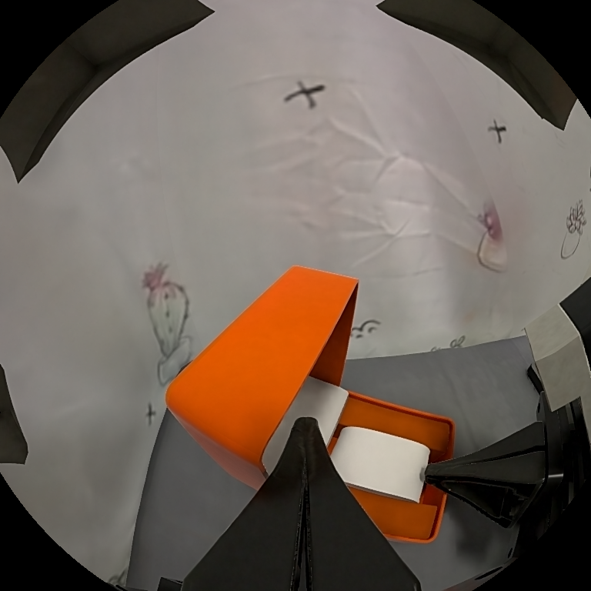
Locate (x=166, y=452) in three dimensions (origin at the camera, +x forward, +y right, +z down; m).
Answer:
(0.153, -0.112, 0.136)

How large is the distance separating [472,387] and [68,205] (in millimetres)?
369

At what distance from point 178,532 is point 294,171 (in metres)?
0.27

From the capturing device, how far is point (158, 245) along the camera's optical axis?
169 mm

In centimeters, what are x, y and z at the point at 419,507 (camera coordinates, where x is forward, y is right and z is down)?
(9.3, 7.8, 13.5)

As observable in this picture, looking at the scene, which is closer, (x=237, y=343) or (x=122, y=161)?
(x=237, y=343)

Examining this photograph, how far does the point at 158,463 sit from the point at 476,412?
0.31 m

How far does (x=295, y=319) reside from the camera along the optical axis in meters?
0.09

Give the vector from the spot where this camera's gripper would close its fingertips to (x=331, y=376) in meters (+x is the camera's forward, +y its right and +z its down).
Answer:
(0.081, 0.022, 0.006)

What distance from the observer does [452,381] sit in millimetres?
210

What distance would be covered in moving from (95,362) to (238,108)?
17.5 cm

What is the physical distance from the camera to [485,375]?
20.8 centimetres

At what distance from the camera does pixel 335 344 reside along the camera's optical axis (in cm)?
15.0

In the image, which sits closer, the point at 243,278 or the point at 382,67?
the point at 382,67

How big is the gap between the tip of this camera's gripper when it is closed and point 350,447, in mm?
73

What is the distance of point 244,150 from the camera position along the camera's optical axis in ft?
0.43

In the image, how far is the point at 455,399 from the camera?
190 millimetres

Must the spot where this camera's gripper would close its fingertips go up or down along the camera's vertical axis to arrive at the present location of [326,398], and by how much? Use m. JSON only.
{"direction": "down", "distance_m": 0.021}

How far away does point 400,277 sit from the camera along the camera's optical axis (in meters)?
0.19

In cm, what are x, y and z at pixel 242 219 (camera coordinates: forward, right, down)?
(16.5, -3.9, -5.6)

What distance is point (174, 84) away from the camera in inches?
4.00

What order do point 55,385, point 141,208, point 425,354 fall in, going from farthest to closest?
point 425,354, point 141,208, point 55,385

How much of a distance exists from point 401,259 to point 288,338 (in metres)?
0.14

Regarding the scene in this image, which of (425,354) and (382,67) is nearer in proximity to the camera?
(382,67)

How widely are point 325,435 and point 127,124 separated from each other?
250 mm

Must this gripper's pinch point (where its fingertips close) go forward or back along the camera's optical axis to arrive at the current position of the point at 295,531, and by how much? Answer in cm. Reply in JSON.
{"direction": "back", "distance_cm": 5.6}

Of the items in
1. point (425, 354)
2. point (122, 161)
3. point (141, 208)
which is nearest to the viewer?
point (122, 161)
